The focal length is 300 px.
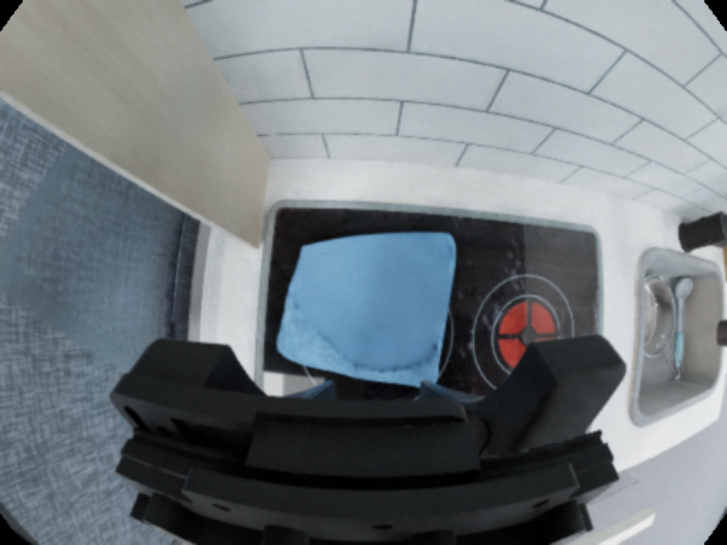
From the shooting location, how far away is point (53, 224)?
0.391 feet

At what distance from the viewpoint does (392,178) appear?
0.216m

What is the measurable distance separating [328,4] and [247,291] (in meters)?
0.185

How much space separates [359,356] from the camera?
18.8 cm

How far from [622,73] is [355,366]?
0.755ft

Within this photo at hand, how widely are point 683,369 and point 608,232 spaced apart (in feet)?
1.002

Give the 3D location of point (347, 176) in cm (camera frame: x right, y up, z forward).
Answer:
(-1.2, 7.2, 21.7)

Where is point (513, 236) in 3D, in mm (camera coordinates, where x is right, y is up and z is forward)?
(112, 27, 205)

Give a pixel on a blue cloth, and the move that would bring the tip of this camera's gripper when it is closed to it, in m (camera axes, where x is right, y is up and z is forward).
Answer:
[389, 290], offset (0.009, 0.050, 0.040)

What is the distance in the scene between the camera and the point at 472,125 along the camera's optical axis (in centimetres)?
16.1

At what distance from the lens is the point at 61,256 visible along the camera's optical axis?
0.129 metres

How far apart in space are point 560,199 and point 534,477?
25.4cm

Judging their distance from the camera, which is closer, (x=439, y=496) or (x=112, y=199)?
(x=439, y=496)

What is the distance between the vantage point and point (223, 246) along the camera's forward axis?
0.211m

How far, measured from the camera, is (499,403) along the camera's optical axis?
0.059 meters

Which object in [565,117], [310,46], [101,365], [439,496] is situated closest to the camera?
[439,496]

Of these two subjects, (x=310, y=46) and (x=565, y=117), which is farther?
(x=565, y=117)

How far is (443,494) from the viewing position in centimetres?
2.6
